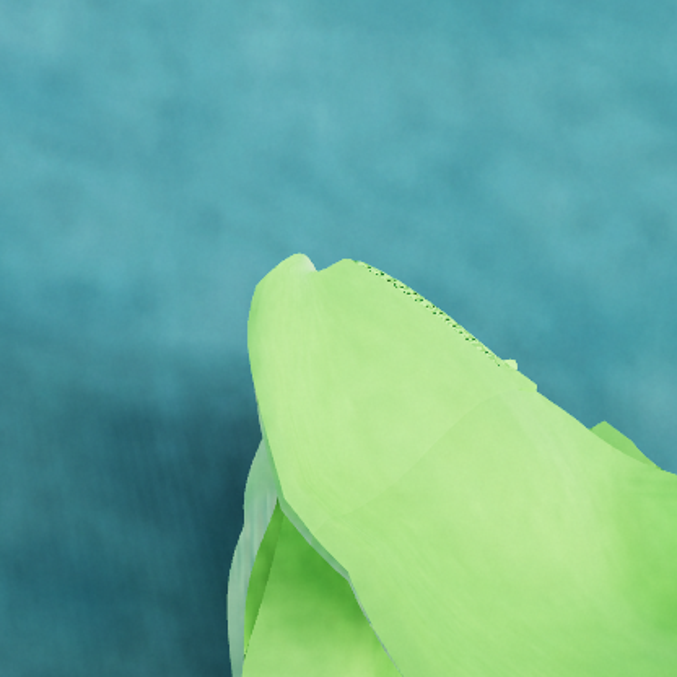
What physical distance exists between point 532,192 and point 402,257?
0.110ft

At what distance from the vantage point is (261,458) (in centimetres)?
14.3

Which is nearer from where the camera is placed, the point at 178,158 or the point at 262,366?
the point at 262,366

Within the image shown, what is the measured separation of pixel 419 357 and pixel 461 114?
0.350 ft

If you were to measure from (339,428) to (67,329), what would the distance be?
0.114m

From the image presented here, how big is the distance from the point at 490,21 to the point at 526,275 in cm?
5.9

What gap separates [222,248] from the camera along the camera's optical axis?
0.189 meters

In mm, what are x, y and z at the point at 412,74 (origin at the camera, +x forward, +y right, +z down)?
(189, 17, -61)

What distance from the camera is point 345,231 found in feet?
0.626

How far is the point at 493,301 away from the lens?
0.639 ft

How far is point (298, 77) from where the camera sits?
7.37 inches

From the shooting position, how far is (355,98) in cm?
18.9

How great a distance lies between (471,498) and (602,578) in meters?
0.016

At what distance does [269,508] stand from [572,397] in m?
0.092

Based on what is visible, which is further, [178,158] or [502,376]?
[178,158]

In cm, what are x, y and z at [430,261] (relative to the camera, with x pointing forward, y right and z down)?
(19.3, 2.1, -1.8)

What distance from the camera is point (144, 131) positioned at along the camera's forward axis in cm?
18.5

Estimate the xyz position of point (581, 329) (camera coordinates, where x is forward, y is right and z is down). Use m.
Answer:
(0.197, 0.056, -0.003)

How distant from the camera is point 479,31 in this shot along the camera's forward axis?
0.190 meters

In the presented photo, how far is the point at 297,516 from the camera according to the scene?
0.266 ft
